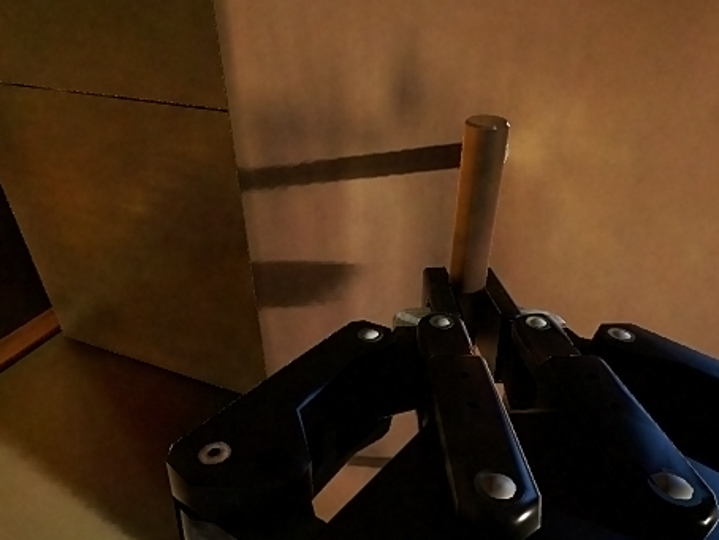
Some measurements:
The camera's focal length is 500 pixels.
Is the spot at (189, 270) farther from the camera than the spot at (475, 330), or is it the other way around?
the spot at (189, 270)
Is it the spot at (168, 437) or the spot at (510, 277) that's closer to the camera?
the spot at (510, 277)
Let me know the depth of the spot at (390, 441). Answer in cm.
24.8 cm
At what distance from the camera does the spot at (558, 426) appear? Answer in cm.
9.5 cm
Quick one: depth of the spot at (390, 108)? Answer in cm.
16.1 cm
